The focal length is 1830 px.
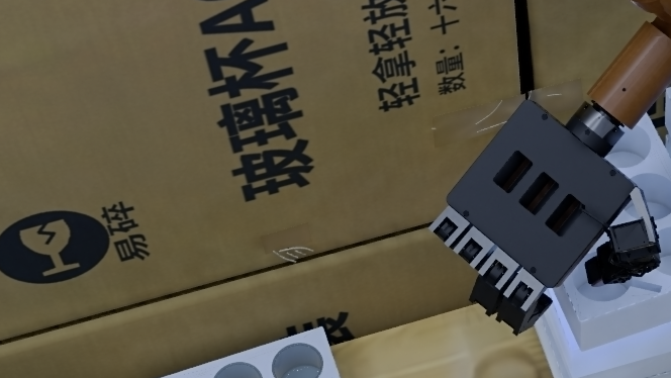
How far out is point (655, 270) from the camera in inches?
66.88

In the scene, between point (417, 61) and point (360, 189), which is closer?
point (417, 61)

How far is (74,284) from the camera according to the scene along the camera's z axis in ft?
6.105

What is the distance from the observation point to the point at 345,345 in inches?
79.94

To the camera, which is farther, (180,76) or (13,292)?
(13,292)

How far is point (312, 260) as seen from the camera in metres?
1.925

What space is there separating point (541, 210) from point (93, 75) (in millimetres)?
411

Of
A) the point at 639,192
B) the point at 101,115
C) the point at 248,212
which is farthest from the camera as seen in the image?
the point at 248,212

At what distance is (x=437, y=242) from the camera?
6.365 ft

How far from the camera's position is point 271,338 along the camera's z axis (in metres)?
2.010

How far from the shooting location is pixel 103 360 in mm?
1966

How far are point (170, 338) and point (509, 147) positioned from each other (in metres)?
0.525

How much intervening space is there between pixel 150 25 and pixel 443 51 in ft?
0.940

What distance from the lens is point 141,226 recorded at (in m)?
1.811

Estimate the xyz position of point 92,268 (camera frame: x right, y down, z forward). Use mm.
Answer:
(-244, 80, 1846)

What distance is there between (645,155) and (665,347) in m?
0.197

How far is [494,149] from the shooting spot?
5.275ft

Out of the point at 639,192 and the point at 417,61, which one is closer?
the point at 639,192

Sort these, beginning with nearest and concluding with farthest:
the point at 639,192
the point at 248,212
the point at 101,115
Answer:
1. the point at 639,192
2. the point at 101,115
3. the point at 248,212

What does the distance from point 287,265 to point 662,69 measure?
0.522m

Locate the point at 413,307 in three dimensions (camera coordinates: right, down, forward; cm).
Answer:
(8.7, 13.2, 203.1)

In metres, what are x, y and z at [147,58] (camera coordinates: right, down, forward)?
(-0.166, -0.115, 1.619)

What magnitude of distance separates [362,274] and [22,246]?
372mm
